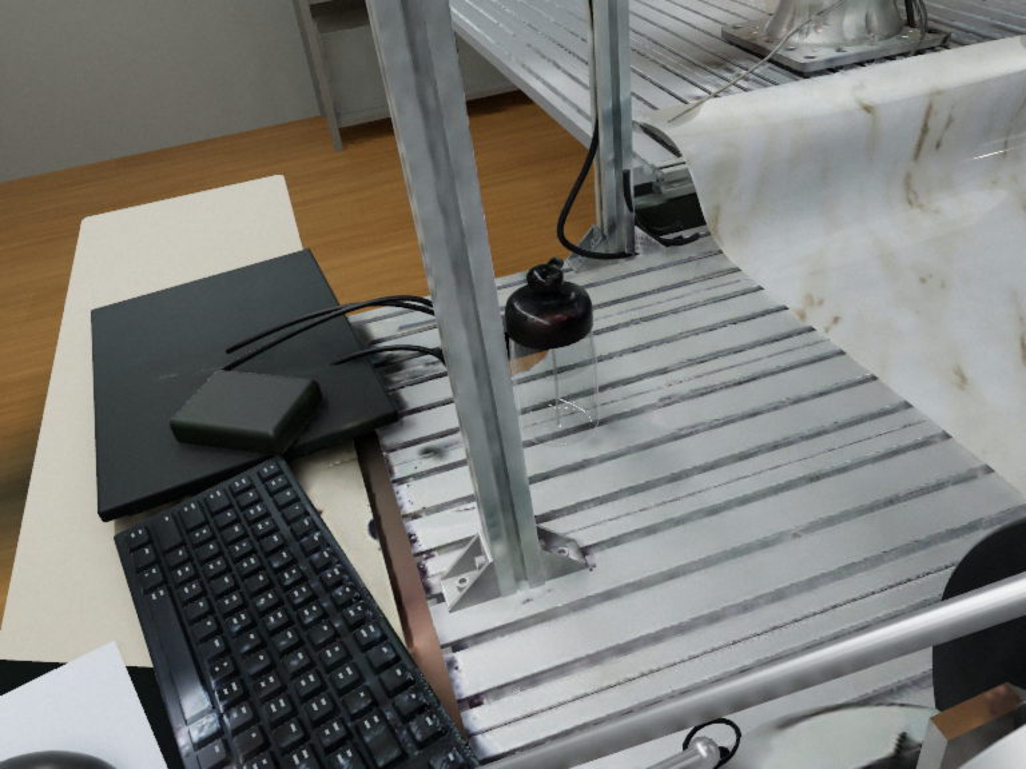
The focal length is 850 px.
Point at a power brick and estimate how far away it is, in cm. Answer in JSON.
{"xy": [230, 422], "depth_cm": 66.1}
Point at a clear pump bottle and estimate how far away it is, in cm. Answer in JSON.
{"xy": [568, 415], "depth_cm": 62.7}
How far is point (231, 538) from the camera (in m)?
0.59
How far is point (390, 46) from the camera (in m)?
0.34
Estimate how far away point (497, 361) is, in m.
0.44
